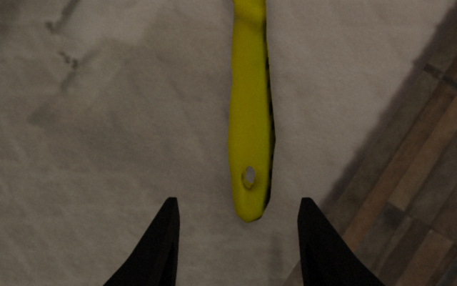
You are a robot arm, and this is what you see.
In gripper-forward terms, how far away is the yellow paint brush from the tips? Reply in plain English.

Around 42 millimeters to go.

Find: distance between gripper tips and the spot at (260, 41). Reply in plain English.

The gap is 72 millimeters.

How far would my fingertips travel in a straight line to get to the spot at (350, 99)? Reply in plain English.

About 78 millimeters from the spot at (350, 99).

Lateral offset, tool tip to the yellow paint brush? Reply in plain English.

Close to 3 millimeters to the right.

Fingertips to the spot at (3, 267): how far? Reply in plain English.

Close to 129 millimeters.

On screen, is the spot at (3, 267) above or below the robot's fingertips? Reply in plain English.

In the photo, the spot at (3, 267) is below the robot's fingertips.

